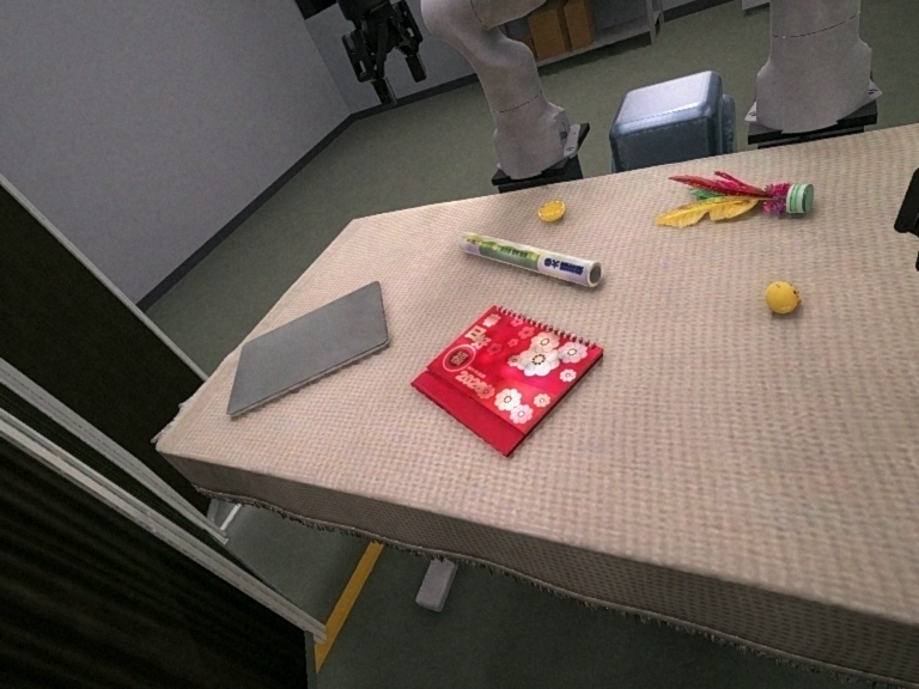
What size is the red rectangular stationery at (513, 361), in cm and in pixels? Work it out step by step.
Physical size ≈ 18.4 cm
Edges: (458, 421), (548, 325)
Apparent size = √((548 − 458)² + (421 − 325)²) = 132 px
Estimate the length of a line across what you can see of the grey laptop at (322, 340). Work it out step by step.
Physical size ≈ 30.7 cm
Edges: (233, 383), (384, 311)
Apparent size = √((384 − 233)² + (383 − 311)²) = 167 px
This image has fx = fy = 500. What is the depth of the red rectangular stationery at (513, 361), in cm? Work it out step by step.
Depth = focal length × physical size / apparent size = 500 × 18.4 / 132 = 69.7 cm
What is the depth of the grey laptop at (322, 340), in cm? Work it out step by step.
Depth = focal length × physical size / apparent size = 500 × 30.7 / 167 = 91.9 cm
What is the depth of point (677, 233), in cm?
75.4
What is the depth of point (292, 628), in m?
1.183
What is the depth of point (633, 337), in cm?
63.7
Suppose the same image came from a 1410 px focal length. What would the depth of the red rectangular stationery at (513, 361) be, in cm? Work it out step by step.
Depth = focal length × physical size / apparent size = 1410 × 18.4 / 132 = 196.5 cm
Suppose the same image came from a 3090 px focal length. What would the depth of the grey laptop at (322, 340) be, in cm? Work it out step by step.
Depth = focal length × physical size / apparent size = 3090 × 30.7 / 167 = 568.0 cm
